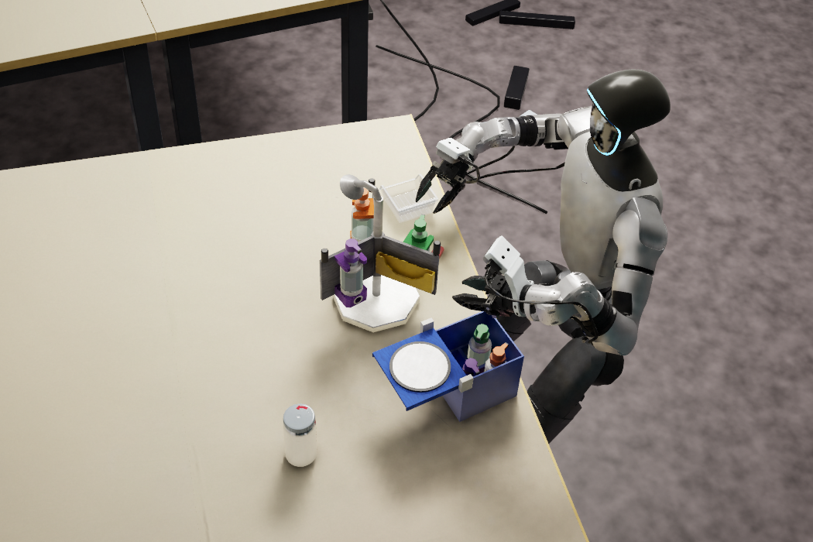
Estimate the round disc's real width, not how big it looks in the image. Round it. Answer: About 0.1 m.
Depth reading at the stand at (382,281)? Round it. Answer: About 2.0 m.
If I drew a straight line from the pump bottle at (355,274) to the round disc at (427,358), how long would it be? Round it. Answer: About 0.2 m.
